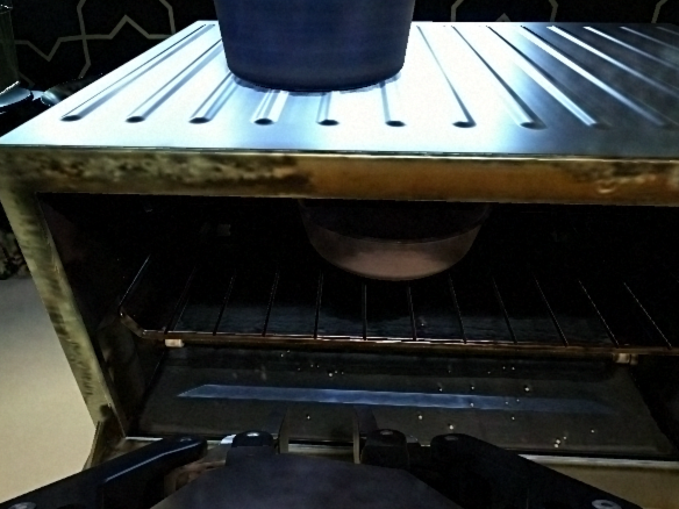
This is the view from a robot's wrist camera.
From the viewpoint of this photo, the oven rack near 383,342 is 24.9 cm away.
From the viewpoint of this photo, the blue bowl near 267,44 is 22.8 cm away.
From the viewpoint of this photo, the spot at pixel 528,13 is 53.9 cm away.
From the viewpoint of this photo, the spot at pixel 237,246 is 46.2 cm away.
From the viewpoint of this photo, the spot at pixel 301,30 is 22.0 cm away.
From the viewpoint of this photo, the spot at pixel 624,26 is 40.8 cm away.
Looking through the camera, the spot at pixel 12,389 is about 41.4 cm away.
